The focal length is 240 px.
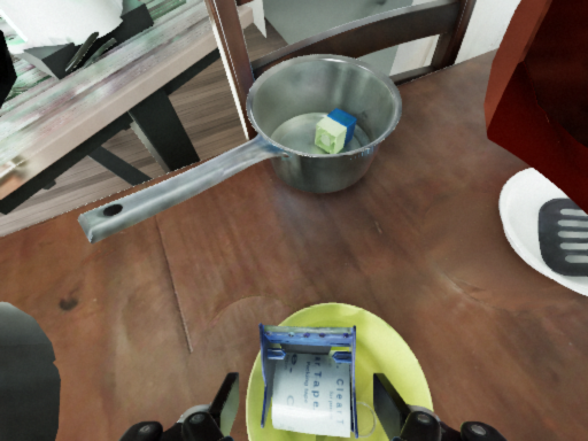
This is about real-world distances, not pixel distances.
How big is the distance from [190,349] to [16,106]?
0.378 meters

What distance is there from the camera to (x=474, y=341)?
8.40 inches

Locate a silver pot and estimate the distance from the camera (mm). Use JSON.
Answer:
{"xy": [329, 83], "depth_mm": 300}

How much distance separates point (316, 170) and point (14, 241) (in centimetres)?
34.6

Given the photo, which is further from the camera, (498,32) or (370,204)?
(498,32)

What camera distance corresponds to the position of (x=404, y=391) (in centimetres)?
17.9

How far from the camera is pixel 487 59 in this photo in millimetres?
400

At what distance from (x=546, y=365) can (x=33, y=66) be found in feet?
2.246

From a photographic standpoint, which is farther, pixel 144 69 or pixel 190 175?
pixel 144 69

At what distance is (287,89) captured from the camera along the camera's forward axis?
297 mm

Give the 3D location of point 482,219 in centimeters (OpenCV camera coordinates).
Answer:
(20.7, -0.1, 26.7)

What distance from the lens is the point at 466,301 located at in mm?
229

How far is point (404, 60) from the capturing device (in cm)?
78.8

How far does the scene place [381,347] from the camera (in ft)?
0.647

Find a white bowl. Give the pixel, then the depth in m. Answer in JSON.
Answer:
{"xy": [536, 190], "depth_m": 0.263}

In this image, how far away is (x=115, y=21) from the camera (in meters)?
0.347

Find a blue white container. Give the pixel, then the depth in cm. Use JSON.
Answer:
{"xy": [309, 404], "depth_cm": 15.2}

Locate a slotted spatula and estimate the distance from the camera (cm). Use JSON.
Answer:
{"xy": [546, 211], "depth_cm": 26.0}

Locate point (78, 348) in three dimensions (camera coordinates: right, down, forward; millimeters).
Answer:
(-196, 116, 222)

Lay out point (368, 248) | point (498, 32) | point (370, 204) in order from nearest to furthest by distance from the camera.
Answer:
point (368, 248)
point (370, 204)
point (498, 32)

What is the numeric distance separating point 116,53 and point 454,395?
1.876 feet
